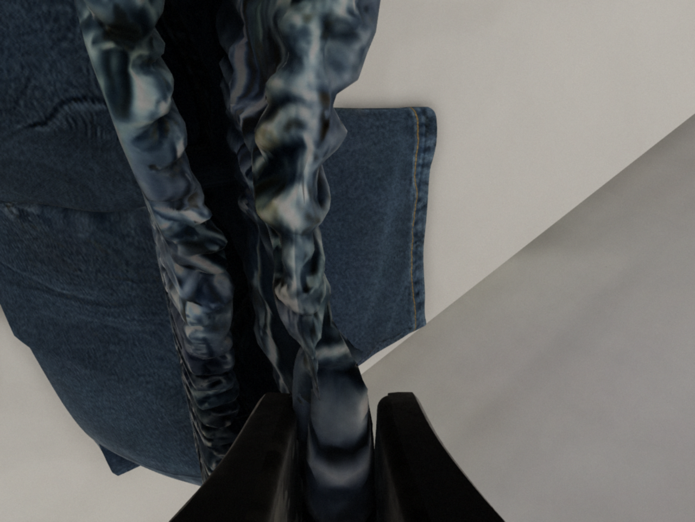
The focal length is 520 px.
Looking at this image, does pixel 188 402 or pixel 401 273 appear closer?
pixel 188 402

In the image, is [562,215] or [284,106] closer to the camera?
[284,106]

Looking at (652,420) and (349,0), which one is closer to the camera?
(349,0)

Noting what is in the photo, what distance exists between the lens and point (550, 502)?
36.4cm

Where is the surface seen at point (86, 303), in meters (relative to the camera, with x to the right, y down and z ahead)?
(-0.111, 0.018, 0.222)

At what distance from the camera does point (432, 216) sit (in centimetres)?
40.5

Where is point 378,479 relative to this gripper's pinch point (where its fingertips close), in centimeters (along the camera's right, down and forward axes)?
(0.6, 0.0, -1.1)

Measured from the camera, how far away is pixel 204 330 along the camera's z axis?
95mm

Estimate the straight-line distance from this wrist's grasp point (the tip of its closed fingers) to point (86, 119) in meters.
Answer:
0.14

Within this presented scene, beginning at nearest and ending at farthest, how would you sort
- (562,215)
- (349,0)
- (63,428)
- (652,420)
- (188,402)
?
1. (349,0)
2. (188,402)
3. (63,428)
4. (652,420)
5. (562,215)

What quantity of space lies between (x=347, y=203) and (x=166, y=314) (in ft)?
0.57

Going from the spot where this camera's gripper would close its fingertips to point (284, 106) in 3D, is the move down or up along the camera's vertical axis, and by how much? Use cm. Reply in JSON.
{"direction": "up", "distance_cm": 4.7}

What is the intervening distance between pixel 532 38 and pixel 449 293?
0.21 metres

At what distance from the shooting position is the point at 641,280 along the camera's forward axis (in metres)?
0.45

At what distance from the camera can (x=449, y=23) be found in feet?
1.10

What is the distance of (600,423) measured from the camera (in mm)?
385

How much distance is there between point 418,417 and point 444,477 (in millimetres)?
14

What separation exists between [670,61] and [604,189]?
0.13 meters

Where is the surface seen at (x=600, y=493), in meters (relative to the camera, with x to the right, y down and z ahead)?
(0.171, 0.157, 0.355)

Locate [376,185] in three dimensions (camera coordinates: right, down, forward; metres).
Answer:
(0.019, -0.051, 0.350)

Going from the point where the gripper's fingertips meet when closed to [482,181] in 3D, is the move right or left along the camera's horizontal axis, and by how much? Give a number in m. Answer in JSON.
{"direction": "right", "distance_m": 0.107}

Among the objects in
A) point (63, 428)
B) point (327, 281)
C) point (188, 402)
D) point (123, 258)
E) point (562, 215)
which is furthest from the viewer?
point (562, 215)

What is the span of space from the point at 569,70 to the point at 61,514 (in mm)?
496

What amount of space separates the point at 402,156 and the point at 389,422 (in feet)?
0.97

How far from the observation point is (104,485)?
0.38m

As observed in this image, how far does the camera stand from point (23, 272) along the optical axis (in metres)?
0.24

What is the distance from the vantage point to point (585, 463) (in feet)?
1.22
